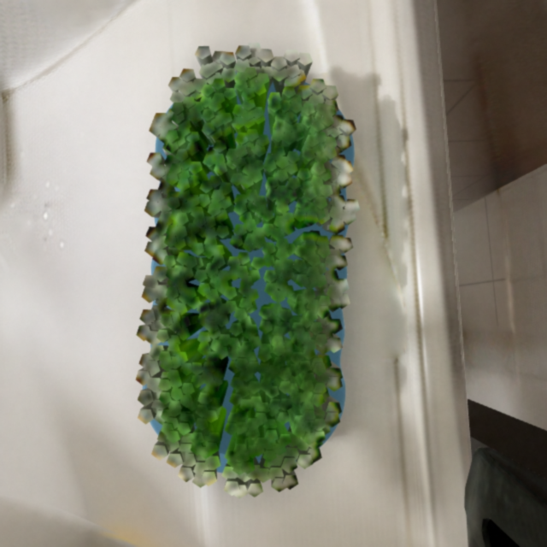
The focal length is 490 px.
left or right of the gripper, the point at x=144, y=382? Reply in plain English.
Relative to the gripper, the point at x=144, y=382 is on the left.
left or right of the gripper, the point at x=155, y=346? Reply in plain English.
Relative to the gripper, the point at x=155, y=346 is on the left.
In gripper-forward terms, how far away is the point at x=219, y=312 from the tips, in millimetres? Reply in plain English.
Ignoring sideways offset, the point at x=219, y=312 is ahead of the fingertips along the gripper's pointing direction by 51 millimetres.
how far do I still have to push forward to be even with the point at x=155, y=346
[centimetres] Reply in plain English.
Looking down the gripper's axis, the fingertips are behind the point at x=155, y=346 by 5.0 centimetres.
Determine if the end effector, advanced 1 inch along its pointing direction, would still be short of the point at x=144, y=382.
Yes.
